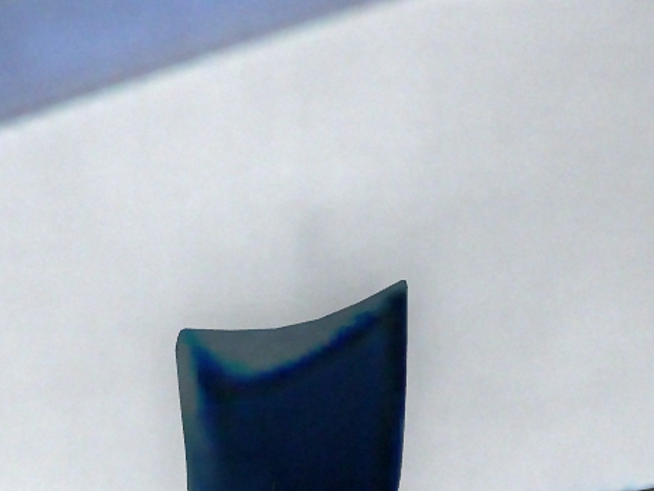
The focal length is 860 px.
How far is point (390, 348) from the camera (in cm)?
8.3
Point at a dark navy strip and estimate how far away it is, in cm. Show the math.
Position in the image: (311, 414)
Opposite edges: (181, 421), (404, 421)
Apparent size = 404 - 181 = 223 px
Real size ≈ 2.2 cm
Distance = focal length × real size / apparent size = 860 × 2.2 / 223 = 8.5 cm
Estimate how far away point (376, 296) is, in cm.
8.2
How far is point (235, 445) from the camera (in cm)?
8.8
